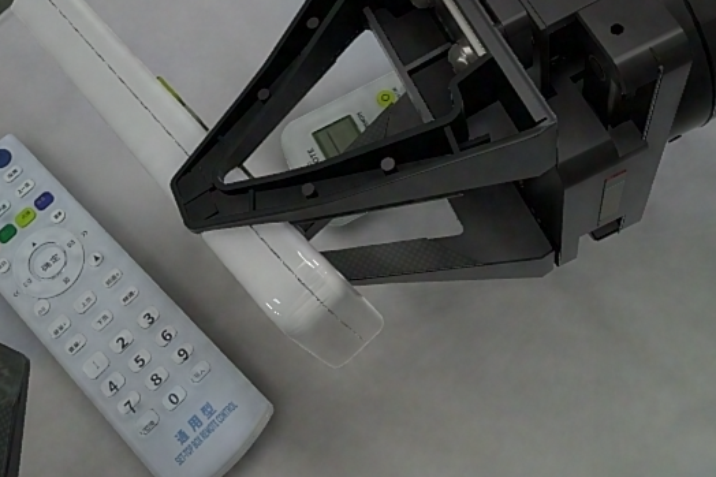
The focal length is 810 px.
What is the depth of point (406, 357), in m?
0.33
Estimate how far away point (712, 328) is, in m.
0.32
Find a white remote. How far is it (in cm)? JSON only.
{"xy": [119, 84], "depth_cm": 20.3}
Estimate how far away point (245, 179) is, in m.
0.18
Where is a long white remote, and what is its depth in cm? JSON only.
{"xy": [90, 290], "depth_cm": 33.7}
